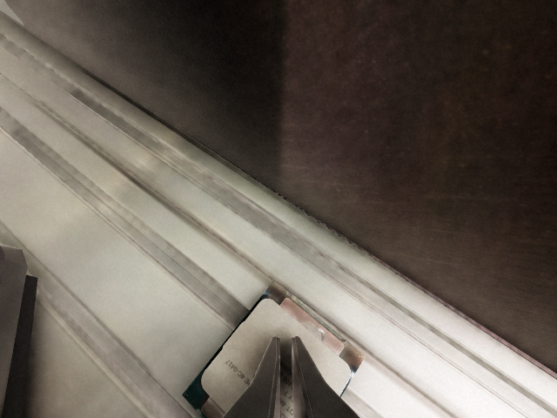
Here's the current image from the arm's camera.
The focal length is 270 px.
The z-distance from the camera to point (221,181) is one hundred forty millimetres.
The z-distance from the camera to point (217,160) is one hundred forty-five millimetres.
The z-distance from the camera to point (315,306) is one hundred thirteen millimetres.
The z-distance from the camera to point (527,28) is thirty-seven millimetres.
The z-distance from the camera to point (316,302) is one hundred fourteen millimetres.
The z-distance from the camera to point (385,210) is eighty-seven millimetres.
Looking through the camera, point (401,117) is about fifty-nine millimetres away.
